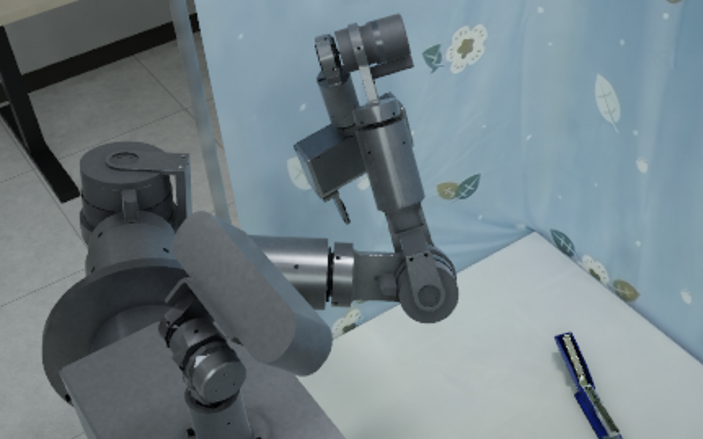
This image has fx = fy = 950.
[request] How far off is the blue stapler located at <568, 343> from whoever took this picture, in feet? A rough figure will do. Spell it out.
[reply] five feet
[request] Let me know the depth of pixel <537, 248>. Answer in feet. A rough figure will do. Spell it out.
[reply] six feet
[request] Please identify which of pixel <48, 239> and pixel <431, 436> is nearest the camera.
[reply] pixel <431, 436>
